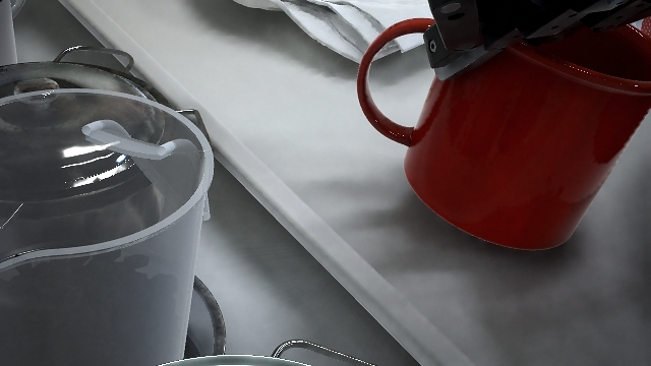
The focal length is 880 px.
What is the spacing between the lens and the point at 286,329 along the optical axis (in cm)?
31.9

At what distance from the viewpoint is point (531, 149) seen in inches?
12.59

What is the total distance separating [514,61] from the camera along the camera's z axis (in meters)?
0.309

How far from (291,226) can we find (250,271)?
3.2 centimetres

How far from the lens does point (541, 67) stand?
0.997ft

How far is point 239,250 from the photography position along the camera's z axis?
35.3 centimetres

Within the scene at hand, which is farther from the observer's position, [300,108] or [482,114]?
[300,108]

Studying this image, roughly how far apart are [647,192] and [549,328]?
0.116m

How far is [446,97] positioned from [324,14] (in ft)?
0.552

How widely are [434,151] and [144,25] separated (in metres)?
0.226

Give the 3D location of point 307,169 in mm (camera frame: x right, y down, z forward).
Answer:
(-8, -6, 396)

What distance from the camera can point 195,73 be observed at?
18.06 inches

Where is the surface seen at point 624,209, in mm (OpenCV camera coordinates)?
(133, 12, 393)

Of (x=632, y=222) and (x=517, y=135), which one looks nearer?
(x=517, y=135)

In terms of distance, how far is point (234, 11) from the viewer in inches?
20.71

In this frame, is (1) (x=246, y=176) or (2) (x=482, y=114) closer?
(2) (x=482, y=114)

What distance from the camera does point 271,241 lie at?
36.0 cm
